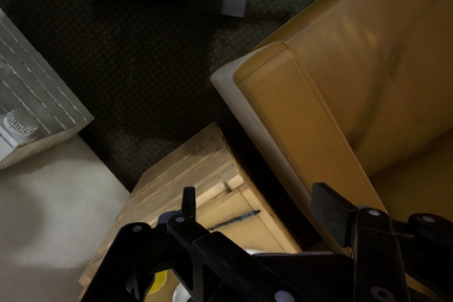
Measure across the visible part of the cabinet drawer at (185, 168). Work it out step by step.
Real size ≈ 38.1 cm
Edge pixels: (118, 214), (225, 142)
Apparent size = √((225 - 118)² + (214 - 142)²) = 129 px
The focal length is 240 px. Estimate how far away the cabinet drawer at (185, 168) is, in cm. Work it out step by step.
Depth = focal length · real size / apparent size = 240 · 38.1 / 129 = 70.9 cm
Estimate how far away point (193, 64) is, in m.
1.03
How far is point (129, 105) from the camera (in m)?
1.08
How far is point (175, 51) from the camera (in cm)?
102.1
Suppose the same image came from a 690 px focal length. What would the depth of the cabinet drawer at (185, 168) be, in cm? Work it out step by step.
Depth = focal length · real size / apparent size = 690 · 38.1 / 129 = 203.8 cm
